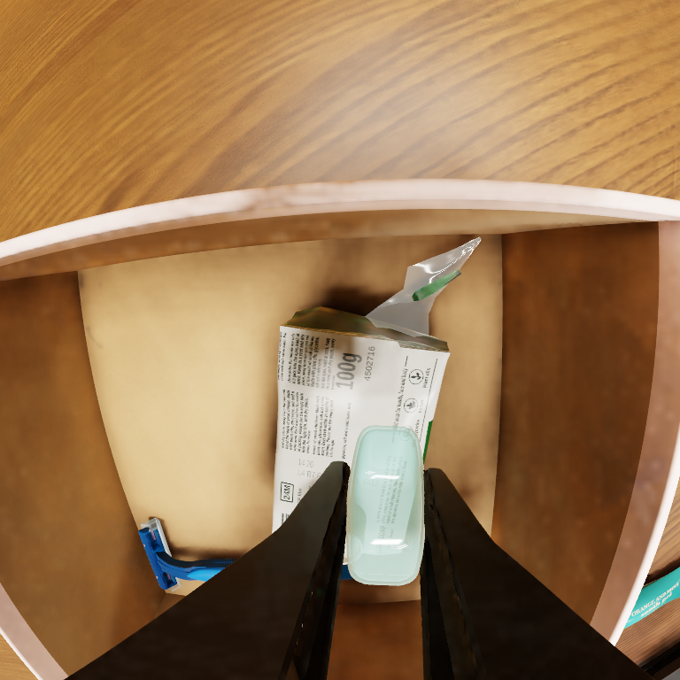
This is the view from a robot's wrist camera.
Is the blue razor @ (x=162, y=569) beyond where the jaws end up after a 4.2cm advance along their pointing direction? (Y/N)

N

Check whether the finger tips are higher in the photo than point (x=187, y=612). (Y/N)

Y.

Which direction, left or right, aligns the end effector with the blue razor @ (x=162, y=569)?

Left, that's it.

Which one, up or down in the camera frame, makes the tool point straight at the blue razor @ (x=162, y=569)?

Go down.

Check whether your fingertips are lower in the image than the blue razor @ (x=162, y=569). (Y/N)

N.

